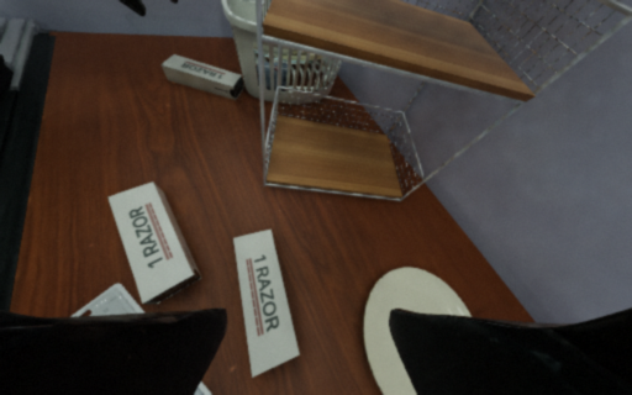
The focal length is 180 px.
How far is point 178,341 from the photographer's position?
0.063 m

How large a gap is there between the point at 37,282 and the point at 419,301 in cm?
53.6

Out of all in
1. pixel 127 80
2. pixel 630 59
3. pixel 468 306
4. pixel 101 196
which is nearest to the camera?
pixel 630 59

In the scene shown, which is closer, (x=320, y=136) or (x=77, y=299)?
(x=77, y=299)

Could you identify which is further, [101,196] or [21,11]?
[21,11]

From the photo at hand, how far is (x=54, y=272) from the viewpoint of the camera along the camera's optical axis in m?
0.240

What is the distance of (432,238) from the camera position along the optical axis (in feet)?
1.271

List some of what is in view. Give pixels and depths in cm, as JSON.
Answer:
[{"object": "white wire shelf", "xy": [288, 45], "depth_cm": 16.8}, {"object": "razor box", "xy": [137, 214], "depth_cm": 26.1}]

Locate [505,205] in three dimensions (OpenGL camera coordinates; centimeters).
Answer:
(34.6, -1.5, -33.7)

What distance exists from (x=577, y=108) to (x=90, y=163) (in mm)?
734

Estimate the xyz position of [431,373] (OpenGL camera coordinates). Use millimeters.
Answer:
(40, -60, -63)

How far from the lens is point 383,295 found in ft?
0.996

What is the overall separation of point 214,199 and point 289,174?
143 millimetres

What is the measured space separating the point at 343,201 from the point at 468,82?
254 millimetres

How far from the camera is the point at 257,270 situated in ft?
0.848

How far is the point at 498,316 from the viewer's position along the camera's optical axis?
335mm

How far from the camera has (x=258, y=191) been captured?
356 mm

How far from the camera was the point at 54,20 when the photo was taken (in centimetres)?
46.3
